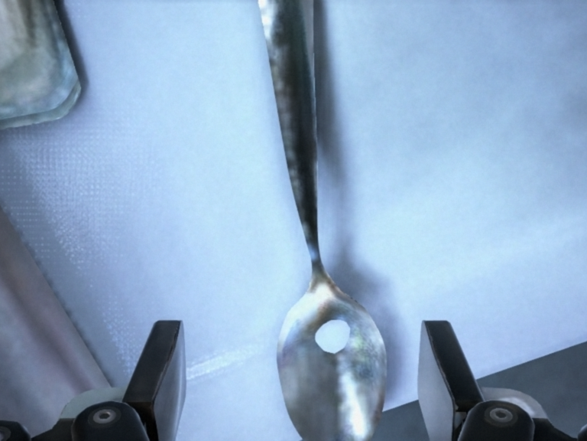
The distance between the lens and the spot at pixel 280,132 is twenty-two centimetres.
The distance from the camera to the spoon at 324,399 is twenty-four centimetres.
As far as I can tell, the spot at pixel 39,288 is twenty-four centimetres from the camera.
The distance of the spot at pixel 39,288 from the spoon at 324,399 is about ten centimetres.
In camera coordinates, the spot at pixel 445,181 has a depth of twenty-two centimetres.
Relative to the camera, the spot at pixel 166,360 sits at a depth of fifteen centimetres.
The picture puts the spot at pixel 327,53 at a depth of twenty-one centimetres.
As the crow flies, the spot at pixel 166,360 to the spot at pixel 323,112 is nine centimetres.
